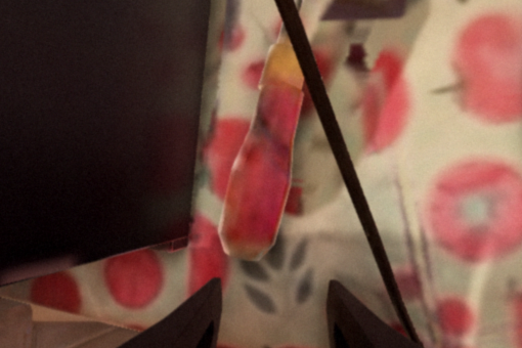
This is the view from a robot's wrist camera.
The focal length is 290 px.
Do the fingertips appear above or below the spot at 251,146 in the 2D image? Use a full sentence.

In the 2D image, the fingertips are below the spot at 251,146.

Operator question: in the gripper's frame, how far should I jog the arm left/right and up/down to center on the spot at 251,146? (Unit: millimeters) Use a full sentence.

The in-plane displacement from the gripper axis to the spot at 251,146 amounts to 8 mm to the left and 51 mm up.

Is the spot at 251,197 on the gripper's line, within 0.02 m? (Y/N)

N

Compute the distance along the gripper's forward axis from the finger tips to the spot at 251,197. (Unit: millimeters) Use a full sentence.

Projected onto the approach axis, the distance from the fingertips to the spot at 251,197 comes to 7 mm.

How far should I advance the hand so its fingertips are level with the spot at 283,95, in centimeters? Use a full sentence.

To be level with the spot at 283,95, the gripper must still advance 2.3 cm.

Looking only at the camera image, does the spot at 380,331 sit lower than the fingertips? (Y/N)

Y.

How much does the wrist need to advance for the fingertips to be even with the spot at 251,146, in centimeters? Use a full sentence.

The approach depth from the fingertips to the spot at 251,146 is about 1.6 cm.

